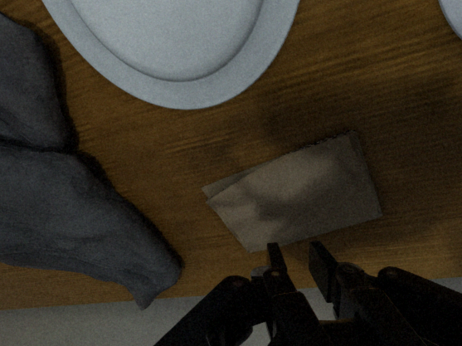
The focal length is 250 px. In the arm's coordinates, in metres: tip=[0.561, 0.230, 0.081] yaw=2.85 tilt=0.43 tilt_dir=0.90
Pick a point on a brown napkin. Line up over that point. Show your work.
Brown napkin: at (303, 195)
Where the gripper would land: (290, 173)
Offset right in the image ≈ 0.016 m
Offset up in the image ≈ -0.025 m
Image right, in the arm's axes = (cos(yaw), sin(yaw)) = (cos(2.85), sin(2.85)) = (-0.958, 0.287)
Image up, in the arm's axes = (-sin(yaw), cos(yaw)) = (-0.287, -0.958)
Move = offset right × image right + offset up × image up = 0.016 × (-0.958, 0.287) + (-0.025) × (-0.287, -0.958) = (-0.008, 0.029) m
Goal = tip + move = (0.561, 0.230) + (-0.008, 0.029) = (0.553, 0.259) m
Length of the move = √((-0.008)² + 0.029²) = 0.030 m
Already lined up (within 0.02 m)? 0.030 ≥ 0.02, so no
